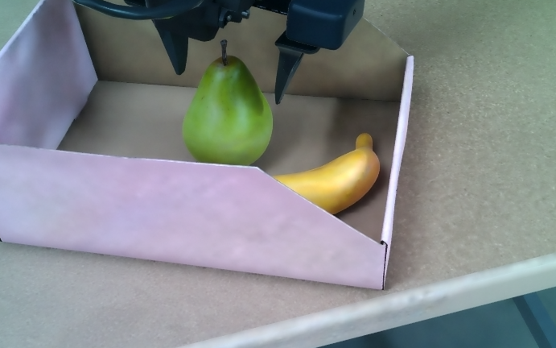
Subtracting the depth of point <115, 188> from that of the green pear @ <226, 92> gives three inches.
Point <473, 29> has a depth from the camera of twenty-eight inches.
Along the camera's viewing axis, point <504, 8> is twenty-nine inches out.
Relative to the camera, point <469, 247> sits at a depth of twenty-one inches.
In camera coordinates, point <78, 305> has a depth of twenty inches.
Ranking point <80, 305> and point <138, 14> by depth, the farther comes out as point <80, 305>.
